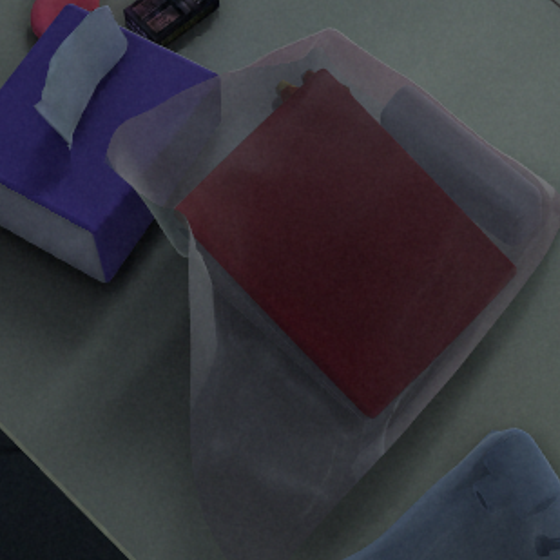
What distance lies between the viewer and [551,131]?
1.21 metres

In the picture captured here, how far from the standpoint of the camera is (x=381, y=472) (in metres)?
1.13

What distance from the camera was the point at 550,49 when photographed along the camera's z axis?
1.23m

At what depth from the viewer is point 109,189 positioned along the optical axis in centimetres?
112.8
